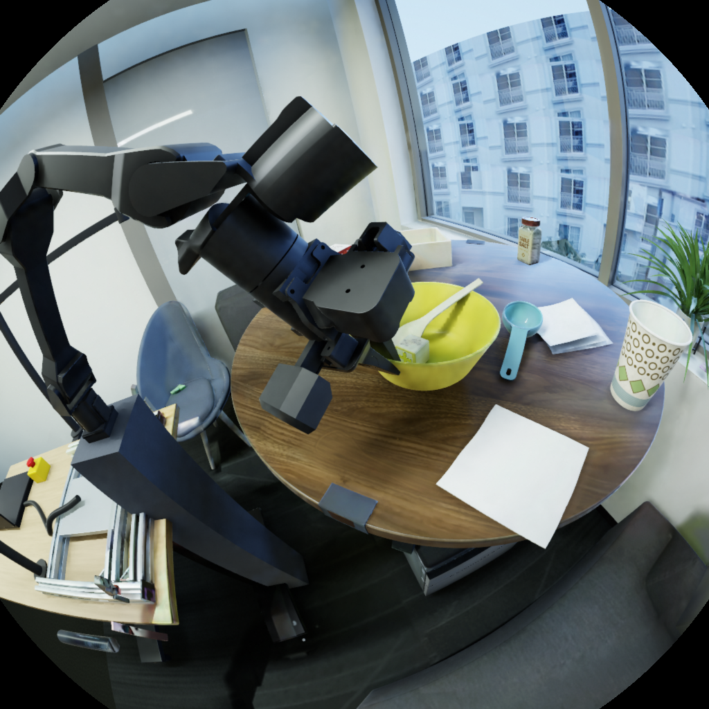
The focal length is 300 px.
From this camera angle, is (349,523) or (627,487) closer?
(349,523)

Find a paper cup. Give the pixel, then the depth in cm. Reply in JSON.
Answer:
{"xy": [639, 365], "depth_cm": 21.4}

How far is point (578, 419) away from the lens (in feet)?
0.863

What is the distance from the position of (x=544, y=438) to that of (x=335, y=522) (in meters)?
1.192

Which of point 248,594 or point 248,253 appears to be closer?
point 248,253

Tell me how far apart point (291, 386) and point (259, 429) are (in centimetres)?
17.6

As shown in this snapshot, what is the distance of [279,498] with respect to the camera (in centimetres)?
133.5

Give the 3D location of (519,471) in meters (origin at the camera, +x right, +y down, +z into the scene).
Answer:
(0.157, 0.111, 0.237)

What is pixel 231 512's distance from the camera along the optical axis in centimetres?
65.9

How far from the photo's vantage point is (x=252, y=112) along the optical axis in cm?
130.5

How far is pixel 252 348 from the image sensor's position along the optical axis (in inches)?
19.30

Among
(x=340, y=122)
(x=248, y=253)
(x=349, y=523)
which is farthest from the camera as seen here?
(x=340, y=122)

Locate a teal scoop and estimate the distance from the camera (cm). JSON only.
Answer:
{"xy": [519, 320], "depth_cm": 40.7}

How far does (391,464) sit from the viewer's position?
0.912 feet

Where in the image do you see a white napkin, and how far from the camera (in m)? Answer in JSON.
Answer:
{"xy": [530, 469], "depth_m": 0.236}

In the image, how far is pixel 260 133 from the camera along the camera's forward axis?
140.3 cm

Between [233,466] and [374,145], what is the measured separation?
212.0 centimetres

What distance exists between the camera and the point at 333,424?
1.092 feet

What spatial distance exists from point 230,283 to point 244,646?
2.056 meters

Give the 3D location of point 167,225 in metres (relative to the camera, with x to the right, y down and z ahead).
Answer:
(-0.122, -0.084, 0.155)

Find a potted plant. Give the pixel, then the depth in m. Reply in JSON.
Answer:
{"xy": [683, 311], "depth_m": 0.442}
